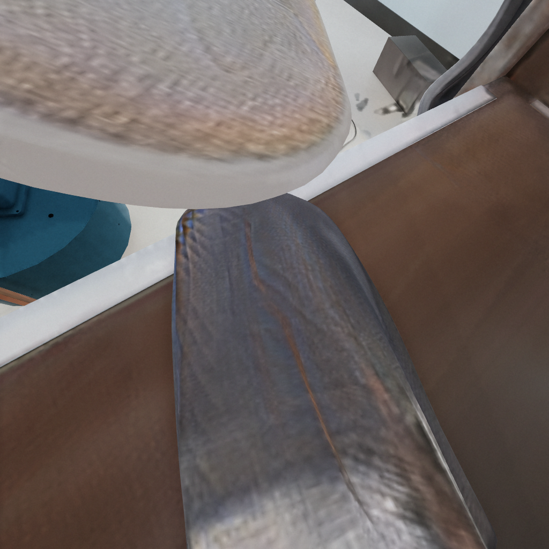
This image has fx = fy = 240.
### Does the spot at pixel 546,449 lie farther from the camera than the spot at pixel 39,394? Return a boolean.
True

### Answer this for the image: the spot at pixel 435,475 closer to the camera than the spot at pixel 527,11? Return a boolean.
True

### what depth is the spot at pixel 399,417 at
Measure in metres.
Approximately 0.075 metres

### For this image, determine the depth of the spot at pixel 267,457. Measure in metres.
Approximately 0.086 metres

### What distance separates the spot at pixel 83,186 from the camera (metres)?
Approximately 0.032 metres

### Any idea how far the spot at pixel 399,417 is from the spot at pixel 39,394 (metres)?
Approximately 0.159 metres

